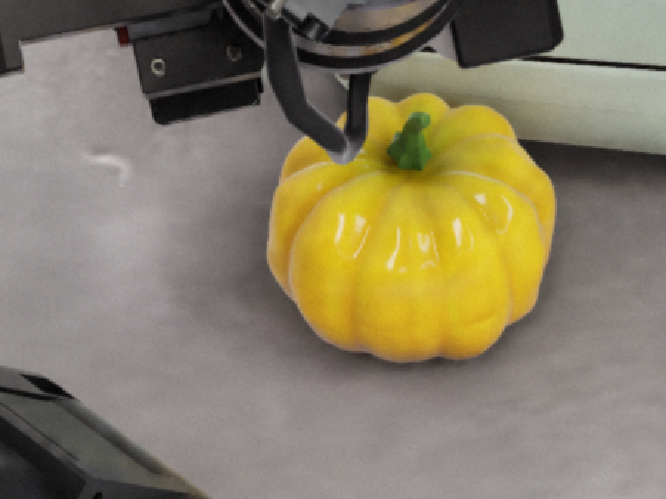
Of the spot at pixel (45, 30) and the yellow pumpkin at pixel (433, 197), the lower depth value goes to the spot at pixel (45, 30).
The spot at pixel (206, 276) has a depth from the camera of 96.2 cm.
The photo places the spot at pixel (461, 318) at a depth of 90.2 cm.
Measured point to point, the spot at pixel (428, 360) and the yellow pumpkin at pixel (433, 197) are 5.6 cm apart.
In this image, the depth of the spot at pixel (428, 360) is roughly 93.0 cm.
